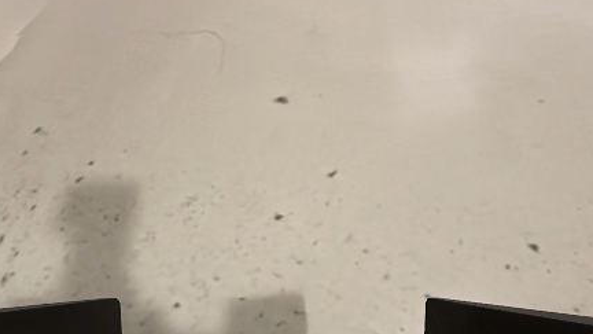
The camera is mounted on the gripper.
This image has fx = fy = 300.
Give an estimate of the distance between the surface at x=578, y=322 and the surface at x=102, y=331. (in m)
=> approximately 0.076 m
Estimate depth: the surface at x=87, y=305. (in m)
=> approximately 0.054 m
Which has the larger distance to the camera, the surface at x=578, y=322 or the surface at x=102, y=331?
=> the surface at x=102, y=331
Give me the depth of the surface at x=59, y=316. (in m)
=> approximately 0.048 m
